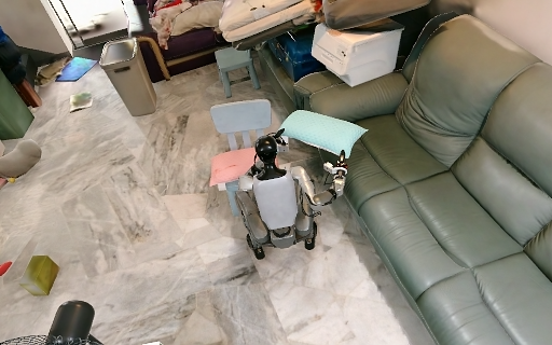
[request] distance camera the blue chair at column 244, row 112
Measure in feet.
[reply] about 8.4 feet
[request] Not the length, the width: how wide is the olive box at column 47, row 268, in feet?
[reply] about 0.6 feet
[request] Tell me how far into the scene the olive box at column 47, row 268 sits, measured from the camera. Measure in feet.
[reply] about 8.4 feet
[request] Which of the tall grey bin at column 132, row 86 and the fan is at the greater distance from the camera?
[reply] the tall grey bin
